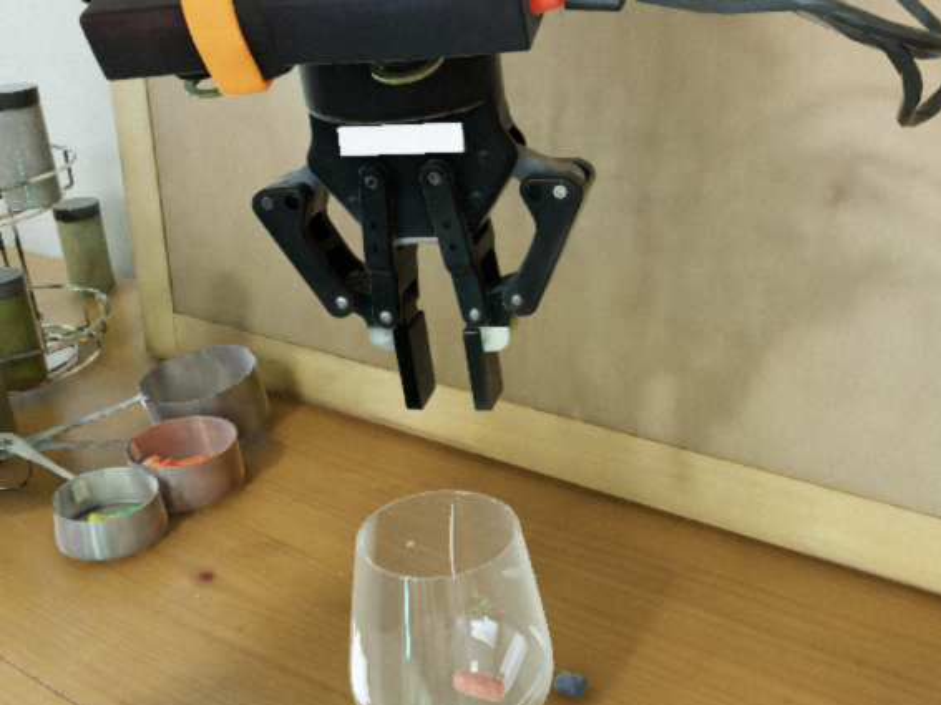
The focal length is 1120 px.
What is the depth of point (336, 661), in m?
0.57
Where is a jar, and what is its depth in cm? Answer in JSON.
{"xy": [87, 252], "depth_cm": 106.7}
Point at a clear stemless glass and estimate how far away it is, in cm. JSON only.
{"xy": [482, 644], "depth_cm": 45.3}
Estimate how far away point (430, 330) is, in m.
0.75
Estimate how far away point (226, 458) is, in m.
0.72
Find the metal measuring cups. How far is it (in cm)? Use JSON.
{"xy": [204, 422], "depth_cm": 75.8}
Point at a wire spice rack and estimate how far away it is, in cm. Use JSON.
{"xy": [63, 354], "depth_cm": 94.3}
